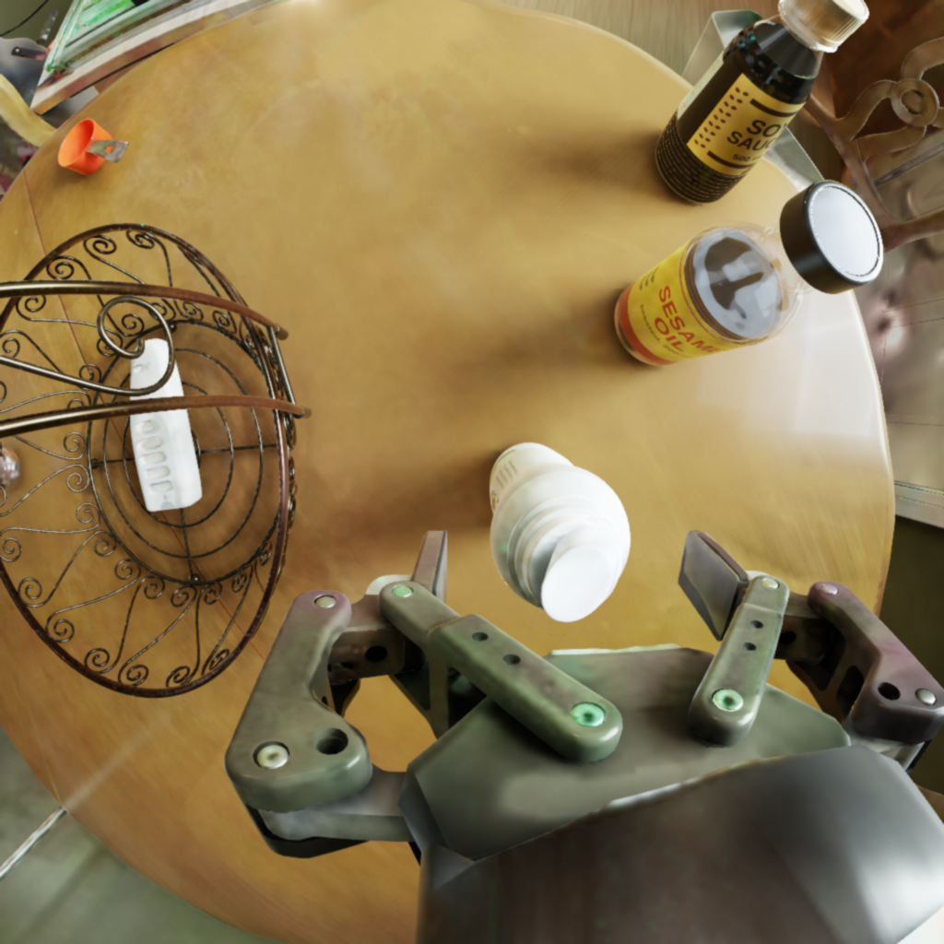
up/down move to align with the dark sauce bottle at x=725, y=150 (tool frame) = Up by 20 centimeters
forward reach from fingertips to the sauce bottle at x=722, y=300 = 4 centimeters
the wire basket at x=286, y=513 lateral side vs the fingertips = Left
